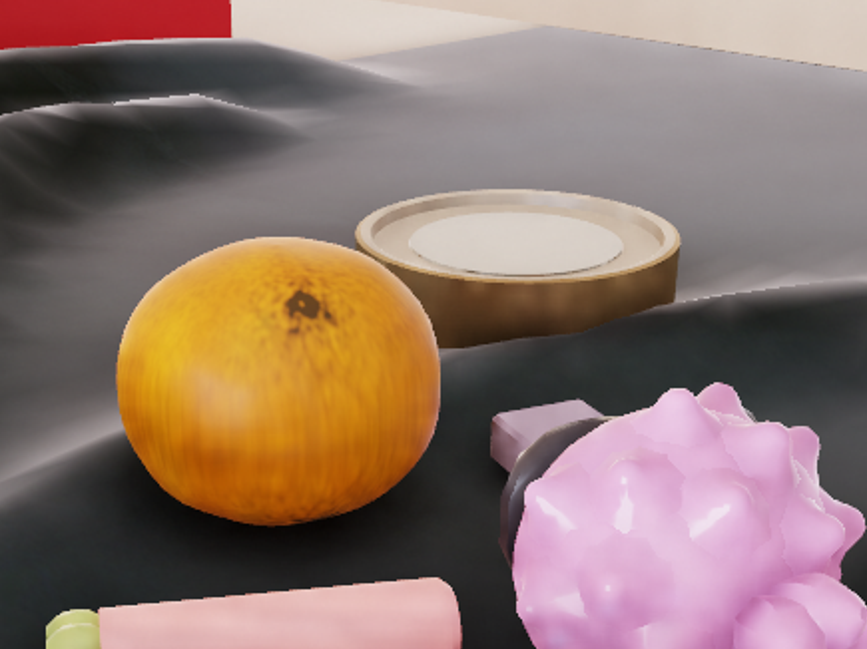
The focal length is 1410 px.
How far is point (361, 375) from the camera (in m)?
0.212
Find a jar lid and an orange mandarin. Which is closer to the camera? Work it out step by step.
Jar lid: pixel (503, 271), depth ≈ 30.2 cm
Orange mandarin: pixel (276, 427), depth ≈ 21.0 cm
Compare the depths: 21.0 < 30.2
Closer to the camera: orange mandarin
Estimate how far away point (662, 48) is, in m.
0.647
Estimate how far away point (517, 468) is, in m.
0.185
